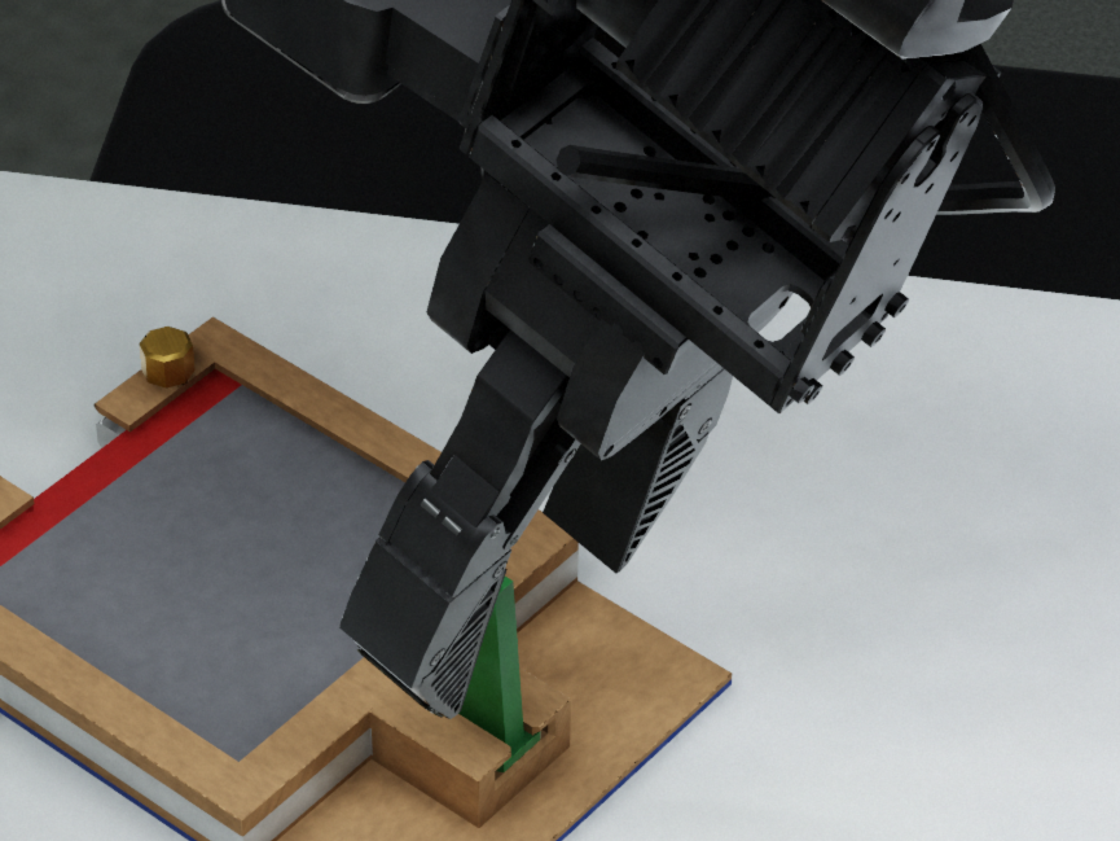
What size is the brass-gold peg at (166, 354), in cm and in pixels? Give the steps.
Physical size ≈ 1.9 cm
Opposite edges: (163, 326), (170, 387)
Size in the image = √((170 - 163)² + (387 - 326)²) = 61 px
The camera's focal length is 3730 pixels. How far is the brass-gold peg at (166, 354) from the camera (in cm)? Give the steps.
Distance = focal length · physical size / size in the image = 3730 · 1.9 / 61 = 116.2 cm
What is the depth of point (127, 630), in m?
1.066
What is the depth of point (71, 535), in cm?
109.2
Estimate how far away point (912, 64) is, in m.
0.756
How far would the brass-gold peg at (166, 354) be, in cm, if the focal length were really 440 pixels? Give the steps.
Distance = focal length · physical size / size in the image = 440 · 1.9 / 61 = 13.7 cm
